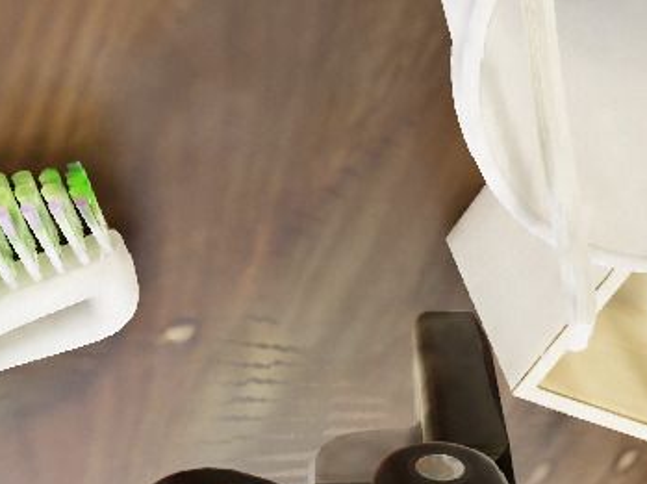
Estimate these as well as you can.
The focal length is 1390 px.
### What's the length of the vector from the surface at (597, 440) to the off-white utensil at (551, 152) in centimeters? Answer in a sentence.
My estimate is 23.5 cm.

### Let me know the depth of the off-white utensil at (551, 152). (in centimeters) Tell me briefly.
Estimated at 21.7 cm.

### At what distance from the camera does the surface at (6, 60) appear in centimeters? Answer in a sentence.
The depth is 31.9 cm.

